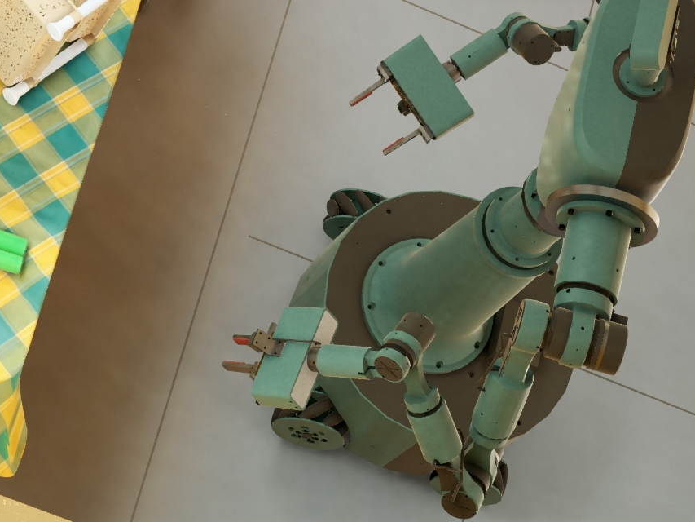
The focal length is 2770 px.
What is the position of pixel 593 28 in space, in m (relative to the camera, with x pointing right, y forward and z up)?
(0.360, 4.046, 0.340)

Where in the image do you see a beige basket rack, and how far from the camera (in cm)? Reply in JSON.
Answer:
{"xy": [59, 24], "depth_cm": 413.4}

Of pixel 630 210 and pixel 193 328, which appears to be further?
pixel 193 328

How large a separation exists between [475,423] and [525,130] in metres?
1.48

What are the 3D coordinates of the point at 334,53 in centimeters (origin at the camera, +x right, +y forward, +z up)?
(-2.5, 536.0, 40.2)

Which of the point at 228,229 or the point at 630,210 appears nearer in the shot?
the point at 630,210

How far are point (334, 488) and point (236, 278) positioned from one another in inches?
16.95

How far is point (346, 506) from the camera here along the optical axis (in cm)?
506.2

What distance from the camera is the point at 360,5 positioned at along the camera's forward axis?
5.42 m

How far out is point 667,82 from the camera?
4.03 metres

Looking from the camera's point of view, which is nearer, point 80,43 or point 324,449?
point 80,43

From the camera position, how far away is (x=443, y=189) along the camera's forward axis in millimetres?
5348

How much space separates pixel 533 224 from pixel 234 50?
3.424ft

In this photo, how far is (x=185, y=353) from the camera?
198.66 inches

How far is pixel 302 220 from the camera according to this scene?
5219mm

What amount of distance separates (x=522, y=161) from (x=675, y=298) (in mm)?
405

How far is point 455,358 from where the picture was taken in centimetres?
490.4

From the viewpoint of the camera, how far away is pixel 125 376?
196.46 inches
